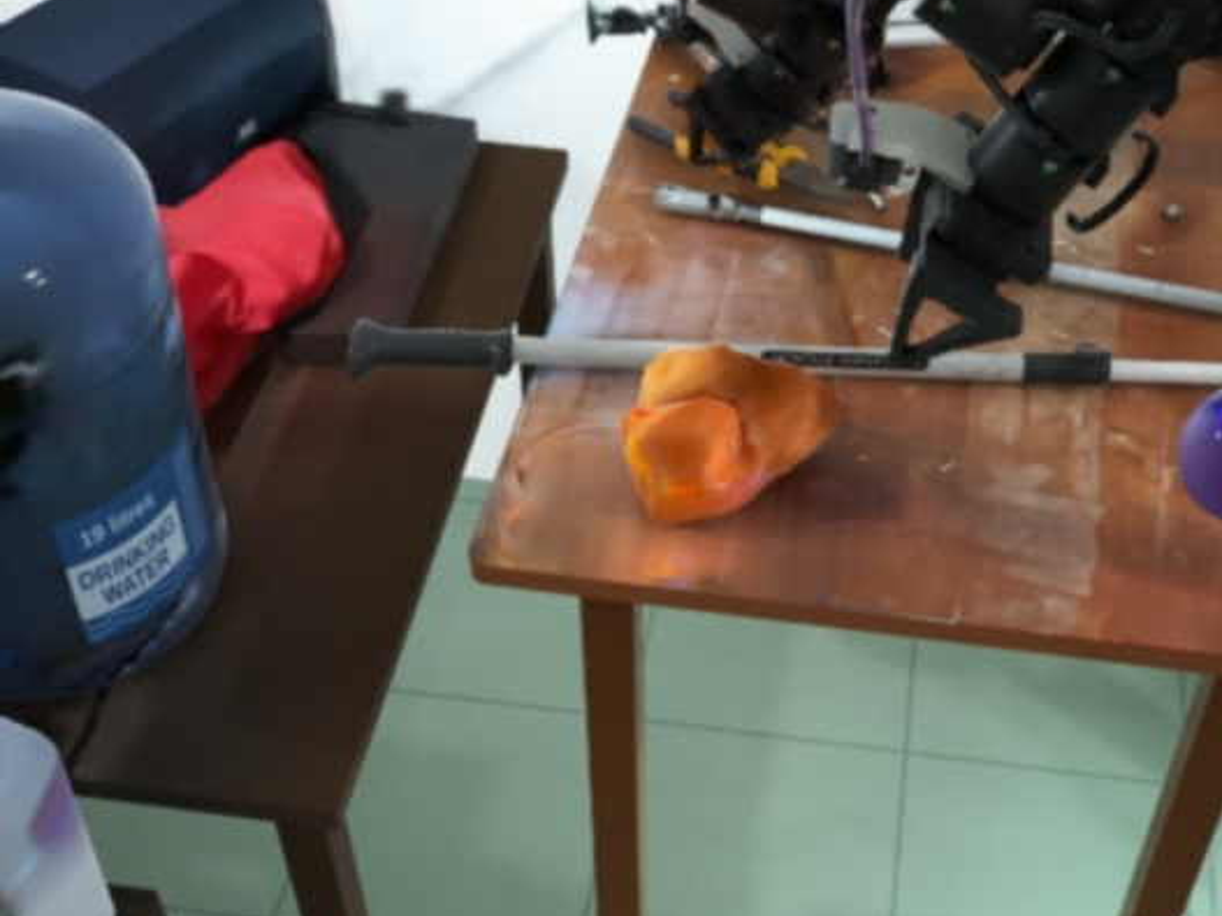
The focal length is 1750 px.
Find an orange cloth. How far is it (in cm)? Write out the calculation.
Location: (701, 400)
Opposite edges: (633, 480), (788, 364)
Size in the image = sqrt((788 - 633)**2 + (480 - 364)**2) = 194 px
Actual size ~ 12.9 cm
Depth = focal length * actual size / size in the image = 1750 * 12.9 / 194 = 116.4 cm
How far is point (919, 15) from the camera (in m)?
0.88
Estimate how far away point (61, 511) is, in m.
1.21
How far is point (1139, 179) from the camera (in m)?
0.95
